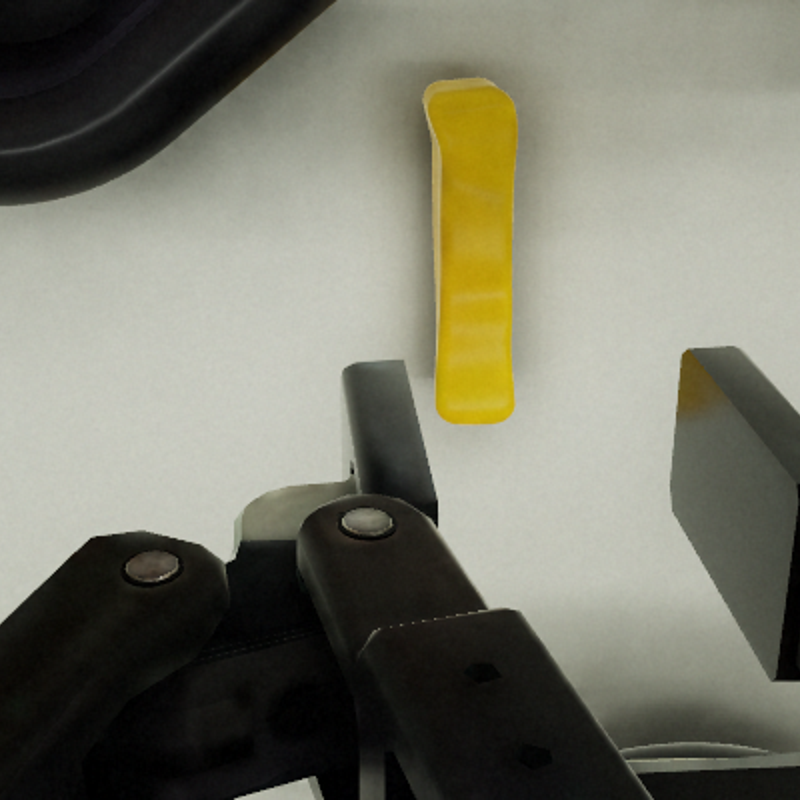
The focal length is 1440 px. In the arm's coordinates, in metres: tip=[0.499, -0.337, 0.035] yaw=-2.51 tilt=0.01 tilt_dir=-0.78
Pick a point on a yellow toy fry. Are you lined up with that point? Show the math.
Yellow toy fry: pixel (453, 109)
Going straight down, the gripper lands at: (475, 304)
Offset right in the picture ≈ -0.003 m
Offset up in the picture ≈ 0.028 m
Picture right, in the arm's axes = (cos(yaw), sin(yaw)) = (cos(-2.51), sin(-2.51)) = (-0.807, -0.590)
Picture up, in the arm's axes = (-sin(yaw), cos(yaw)) = (0.590, -0.807)
Move = offset right * picture right + offset up * picture up = -0.003 * (-0.807, -0.590) + 0.028 * (0.590, -0.807) = (0.019, -0.021) m
New position = tip + move = (0.499, -0.337) + (0.019, -0.021) = (0.518, -0.358) m
Length of the move = sqrt(0.019^2 + (-0.021)^2) = 0.028 m
Lined up (within 0.02 m)? 0.028 >= 0.02, so no
